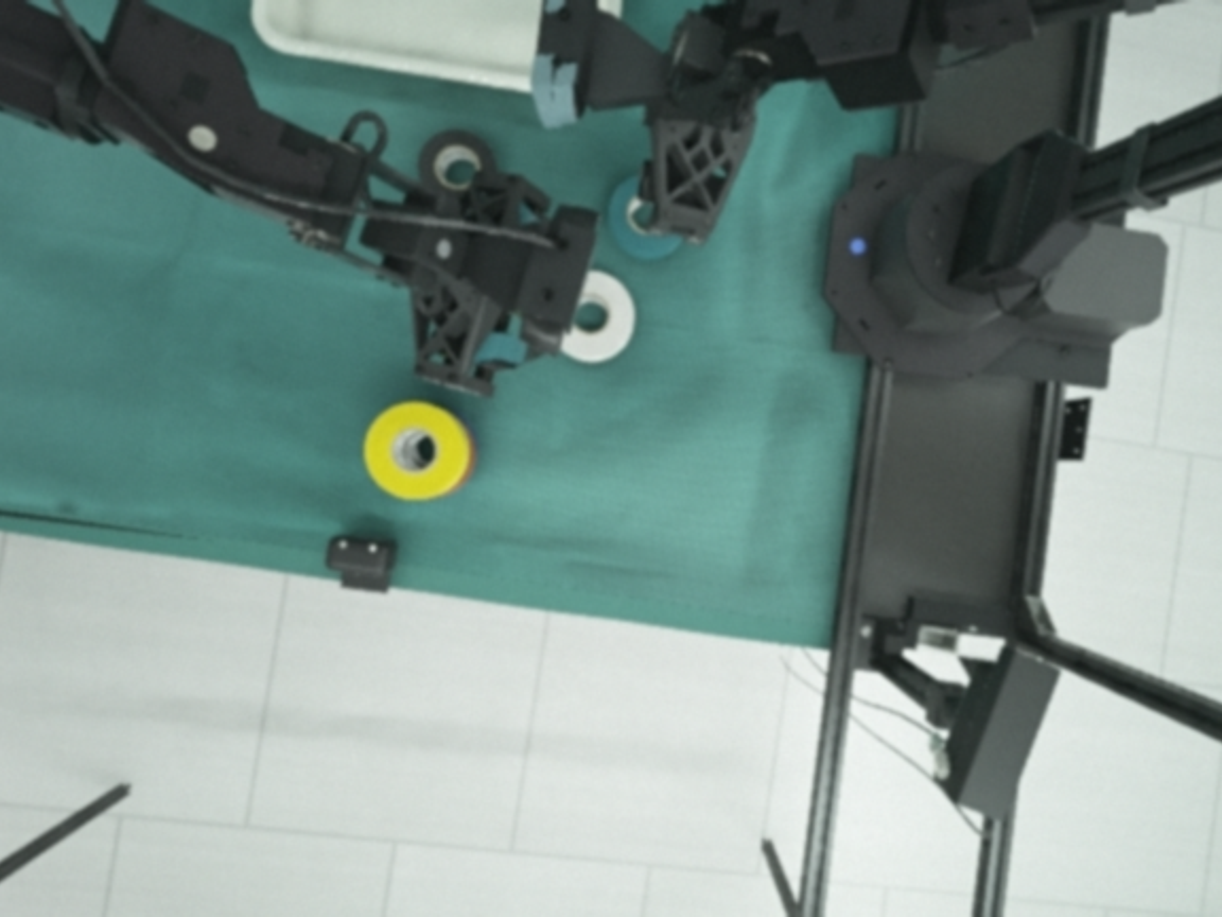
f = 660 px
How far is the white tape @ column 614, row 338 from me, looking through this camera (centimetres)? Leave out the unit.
58.6
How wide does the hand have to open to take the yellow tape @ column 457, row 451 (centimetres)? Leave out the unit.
7.9
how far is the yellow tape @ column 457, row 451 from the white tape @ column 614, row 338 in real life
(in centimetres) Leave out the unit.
16.5
